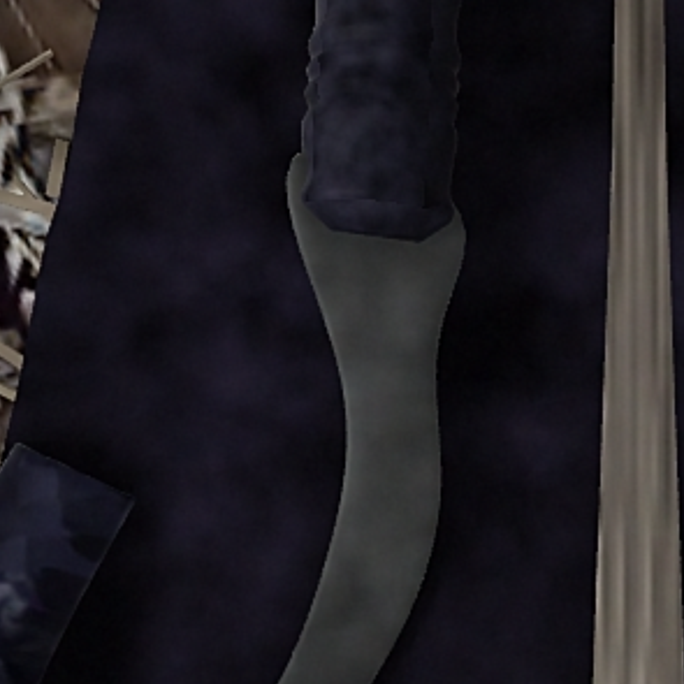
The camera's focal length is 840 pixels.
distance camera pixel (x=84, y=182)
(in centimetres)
I'd say 24 centimetres.
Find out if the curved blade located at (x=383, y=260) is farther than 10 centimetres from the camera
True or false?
true
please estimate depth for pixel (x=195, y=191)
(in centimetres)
Close to 25 centimetres.
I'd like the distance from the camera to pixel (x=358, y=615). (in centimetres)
Pixel (x=358, y=615) sits about 21 centimetres away.
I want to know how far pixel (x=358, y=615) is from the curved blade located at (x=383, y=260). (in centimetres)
9 centimetres
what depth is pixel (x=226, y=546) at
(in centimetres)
Close to 24 centimetres.
